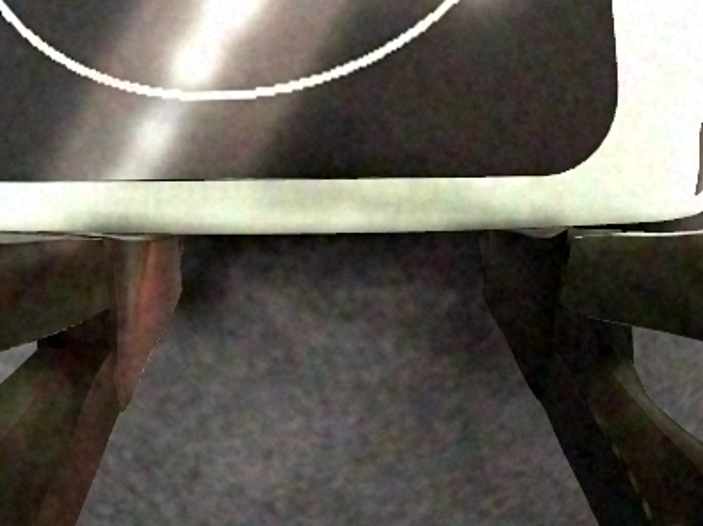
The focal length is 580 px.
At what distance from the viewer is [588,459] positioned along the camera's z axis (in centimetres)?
6.7

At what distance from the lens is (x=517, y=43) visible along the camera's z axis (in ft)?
0.26

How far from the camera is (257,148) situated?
0.08 metres

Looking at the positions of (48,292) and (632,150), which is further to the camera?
(632,150)

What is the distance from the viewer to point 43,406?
0.213 feet

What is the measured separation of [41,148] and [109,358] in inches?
1.32

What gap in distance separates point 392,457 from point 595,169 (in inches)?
3.03

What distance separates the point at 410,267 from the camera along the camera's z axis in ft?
0.39

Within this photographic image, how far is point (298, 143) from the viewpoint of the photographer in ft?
0.26

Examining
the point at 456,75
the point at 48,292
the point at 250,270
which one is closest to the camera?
the point at 48,292

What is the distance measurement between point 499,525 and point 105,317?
0.11 metres

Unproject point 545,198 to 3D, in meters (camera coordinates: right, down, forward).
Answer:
(0.030, -0.009, 0.084)

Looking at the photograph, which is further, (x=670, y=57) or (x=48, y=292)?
(x=670, y=57)

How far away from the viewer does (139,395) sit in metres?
0.12

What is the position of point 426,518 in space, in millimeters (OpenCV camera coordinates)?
(18, 62, 129)

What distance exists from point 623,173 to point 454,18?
36 mm

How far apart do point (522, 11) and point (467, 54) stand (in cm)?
1.2

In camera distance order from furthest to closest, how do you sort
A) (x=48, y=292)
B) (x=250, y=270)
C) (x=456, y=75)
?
1. (x=250, y=270)
2. (x=456, y=75)
3. (x=48, y=292)

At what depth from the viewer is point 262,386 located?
0.397ft

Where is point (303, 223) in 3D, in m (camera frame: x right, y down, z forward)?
(-0.007, -0.006, 0.083)

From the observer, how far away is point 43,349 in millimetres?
73

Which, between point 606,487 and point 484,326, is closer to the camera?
point 606,487

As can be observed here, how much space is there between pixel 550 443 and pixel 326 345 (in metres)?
0.06
